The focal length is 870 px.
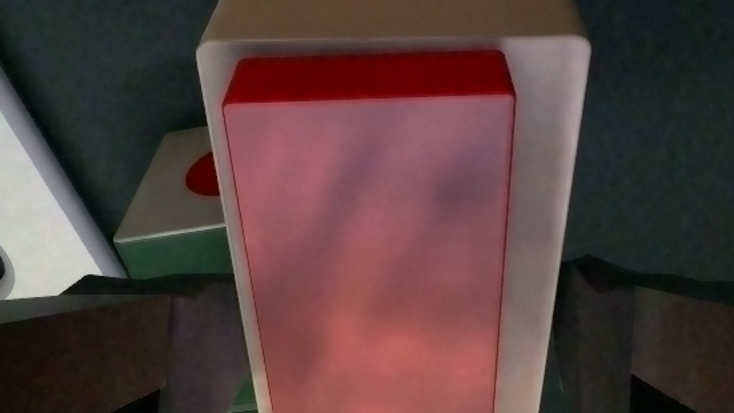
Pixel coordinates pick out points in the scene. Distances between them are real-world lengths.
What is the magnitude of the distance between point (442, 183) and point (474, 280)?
0.012 metres

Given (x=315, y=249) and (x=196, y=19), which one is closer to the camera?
(x=315, y=249)

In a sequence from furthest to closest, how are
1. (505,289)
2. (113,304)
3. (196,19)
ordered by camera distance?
(196,19) > (505,289) > (113,304)

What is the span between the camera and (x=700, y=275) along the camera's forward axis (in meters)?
0.198

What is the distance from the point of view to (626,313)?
0.085m

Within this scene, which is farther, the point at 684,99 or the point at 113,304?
the point at 684,99

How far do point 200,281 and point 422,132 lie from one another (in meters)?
0.037

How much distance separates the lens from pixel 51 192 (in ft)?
0.599

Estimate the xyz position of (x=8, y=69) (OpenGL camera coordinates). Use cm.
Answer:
(-6.9, 2.6, -17.4)

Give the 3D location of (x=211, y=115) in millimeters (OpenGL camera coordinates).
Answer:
(-15, 9, -88)

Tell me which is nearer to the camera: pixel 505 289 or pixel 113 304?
pixel 113 304

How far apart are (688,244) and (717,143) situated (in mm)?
27

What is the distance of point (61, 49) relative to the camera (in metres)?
0.171

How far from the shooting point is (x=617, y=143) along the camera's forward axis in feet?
0.583

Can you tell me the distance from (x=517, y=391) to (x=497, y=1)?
49 mm

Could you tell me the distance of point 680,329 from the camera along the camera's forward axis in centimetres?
7.2

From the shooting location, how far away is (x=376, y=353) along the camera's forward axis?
0.091 meters

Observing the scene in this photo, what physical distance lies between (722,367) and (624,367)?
0.95 inches

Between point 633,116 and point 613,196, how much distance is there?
0.065ft

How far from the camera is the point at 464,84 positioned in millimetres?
74

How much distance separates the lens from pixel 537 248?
9.6 cm

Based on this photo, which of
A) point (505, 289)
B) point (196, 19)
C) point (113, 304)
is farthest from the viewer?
point (196, 19)

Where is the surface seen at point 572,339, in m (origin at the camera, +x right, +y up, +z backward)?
(0.025, -0.016, -0.103)
